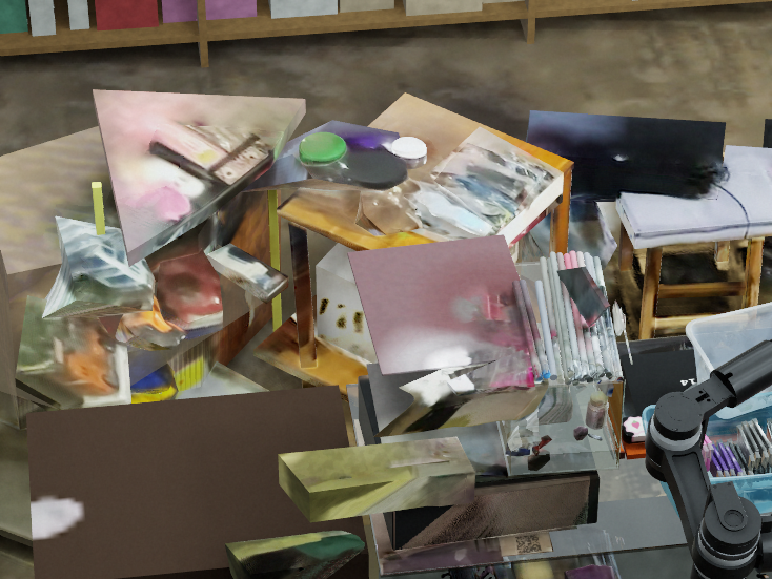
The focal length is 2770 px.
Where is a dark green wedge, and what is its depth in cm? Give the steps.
Position in the image: (298, 565)
Edges: (231, 575), (352, 558)
Apparent size = sqrt((352 - 231)^2 + (575 - 558)^2) = 122 px
True size: about 19.8 cm
Depth = focal length * true size / apparent size = 2770 * 19.8 / 122 = 449.6 cm
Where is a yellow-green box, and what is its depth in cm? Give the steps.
Position in the image: (385, 484)
Edges: (282, 489), (474, 470)
Apparent size = sqrt((474 - 282)^2 + (489 - 470)^2) = 193 px
True size: about 31.1 cm
Depth = focal length * true size / apparent size = 2770 * 31.1 / 193 = 446.4 cm
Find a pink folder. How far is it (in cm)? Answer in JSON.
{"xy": [414, 287], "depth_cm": 458.8}
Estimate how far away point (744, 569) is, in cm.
406.5
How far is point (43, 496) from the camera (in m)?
4.62
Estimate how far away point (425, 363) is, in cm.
444.2
